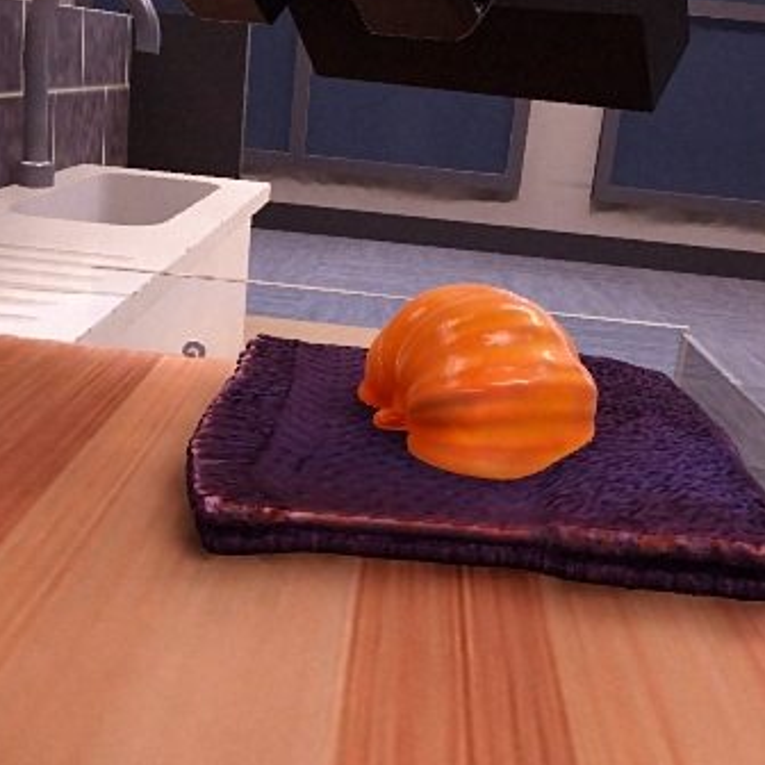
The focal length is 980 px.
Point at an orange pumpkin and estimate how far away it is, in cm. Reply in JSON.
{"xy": [474, 406], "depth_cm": 18.5}
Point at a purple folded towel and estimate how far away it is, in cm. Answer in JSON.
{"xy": [256, 445], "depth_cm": 18.7}
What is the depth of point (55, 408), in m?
0.223
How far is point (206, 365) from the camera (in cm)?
26.3
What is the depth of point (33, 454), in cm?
19.8
